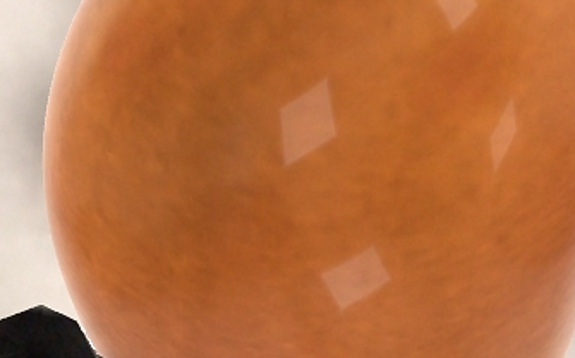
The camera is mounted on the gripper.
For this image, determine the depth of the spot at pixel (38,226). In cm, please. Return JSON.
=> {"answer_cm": 18.8}
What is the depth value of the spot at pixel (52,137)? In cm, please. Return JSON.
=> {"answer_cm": 12.4}
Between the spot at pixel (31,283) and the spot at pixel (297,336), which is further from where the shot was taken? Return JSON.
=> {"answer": "spot at pixel (31,283)"}
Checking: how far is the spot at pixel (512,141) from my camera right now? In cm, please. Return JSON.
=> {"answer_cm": 10.5}
